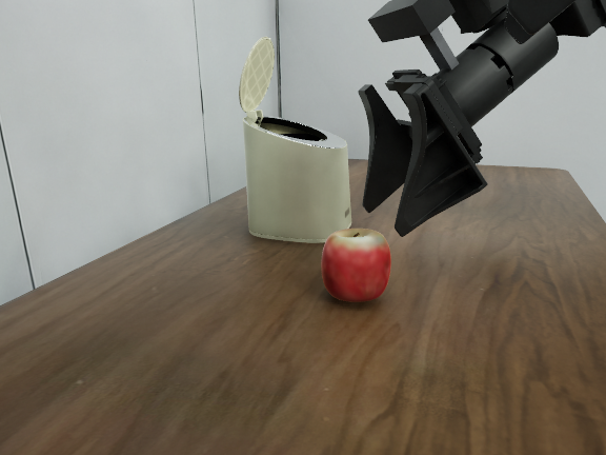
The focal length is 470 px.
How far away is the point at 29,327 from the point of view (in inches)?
16.13

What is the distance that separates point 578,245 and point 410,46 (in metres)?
0.654

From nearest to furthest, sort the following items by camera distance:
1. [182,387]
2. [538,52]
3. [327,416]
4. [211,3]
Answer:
[327,416] < [182,387] < [538,52] < [211,3]

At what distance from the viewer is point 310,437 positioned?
0.287m

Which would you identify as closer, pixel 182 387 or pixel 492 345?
pixel 182 387

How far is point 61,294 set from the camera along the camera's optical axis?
47.2 centimetres

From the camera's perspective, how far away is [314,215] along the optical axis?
601 mm

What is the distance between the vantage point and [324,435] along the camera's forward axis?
28.9 centimetres

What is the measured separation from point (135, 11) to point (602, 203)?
1.000 meters

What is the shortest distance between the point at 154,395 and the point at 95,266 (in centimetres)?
27.0

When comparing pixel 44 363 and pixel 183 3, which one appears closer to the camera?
pixel 44 363

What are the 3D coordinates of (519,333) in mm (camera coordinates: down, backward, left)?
(88, -403, -180)

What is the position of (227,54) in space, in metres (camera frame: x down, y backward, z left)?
(-0.352, -0.942, 0.153)

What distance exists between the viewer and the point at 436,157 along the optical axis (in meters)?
0.391

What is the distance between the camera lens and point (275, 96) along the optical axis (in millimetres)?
1201

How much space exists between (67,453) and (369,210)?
333 mm

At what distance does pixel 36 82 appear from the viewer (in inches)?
22.02
